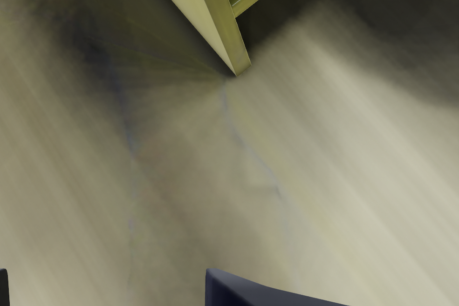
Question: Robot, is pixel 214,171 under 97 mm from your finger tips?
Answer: No

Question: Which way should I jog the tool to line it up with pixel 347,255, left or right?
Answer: Right

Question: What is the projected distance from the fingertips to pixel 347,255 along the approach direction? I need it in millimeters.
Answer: 121 mm

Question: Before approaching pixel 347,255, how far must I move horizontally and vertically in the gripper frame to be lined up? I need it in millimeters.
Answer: Right by 91 mm and down by 48 mm

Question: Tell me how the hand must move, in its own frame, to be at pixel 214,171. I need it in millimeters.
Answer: Right by 37 mm, down by 21 mm and forward by 155 mm

